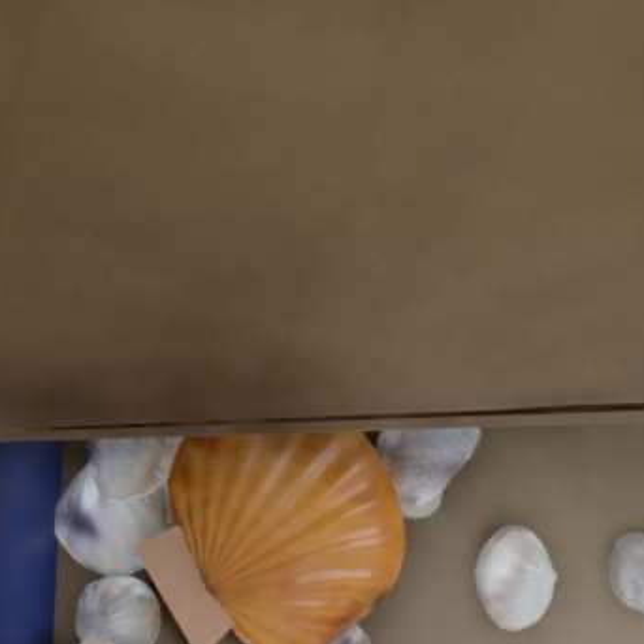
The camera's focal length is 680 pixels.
> what's the real distance the small white seashell located at 637,573 to the orange seashell located at 258,548
Use inches. A rough figure will do. Answer in JSON.
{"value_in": 4}
> what's the real distance pixel 319,547 to pixel 466,194
Use inches. A rough figure will do. Answer in JSON.
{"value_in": 4}
> what's the real distance pixel 552,607 to pixel 44,560
Use inches. A rough figure will do. Answer in JSON.
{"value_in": 5}
> what's the real distance pixel 513,102 to pixel 313,400
Use inches. A rough figure will do. Answer in JSON.
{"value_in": 3}
> By how much does the camera's distance to the small white seashell located at 637,573 exceed its distance to pixel 466,194, in inches? A rough figure will do. Answer in JSON.
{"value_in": 4}
